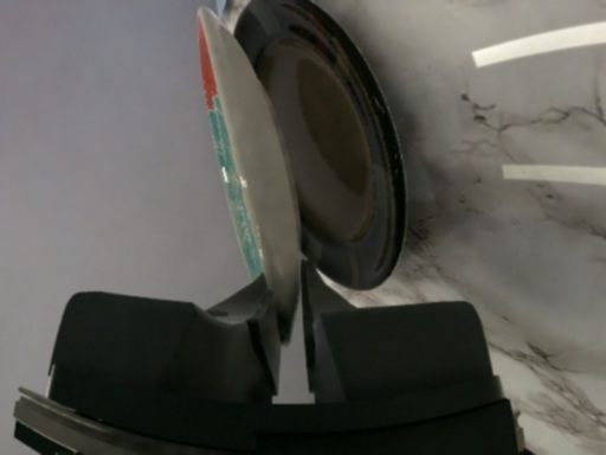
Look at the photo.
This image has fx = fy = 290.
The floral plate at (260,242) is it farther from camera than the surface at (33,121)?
no
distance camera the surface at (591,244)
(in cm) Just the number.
6.4
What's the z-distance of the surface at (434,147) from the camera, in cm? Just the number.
11.8
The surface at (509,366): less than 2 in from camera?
no
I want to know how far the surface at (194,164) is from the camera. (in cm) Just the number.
33.1
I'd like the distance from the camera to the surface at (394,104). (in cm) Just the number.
12.7
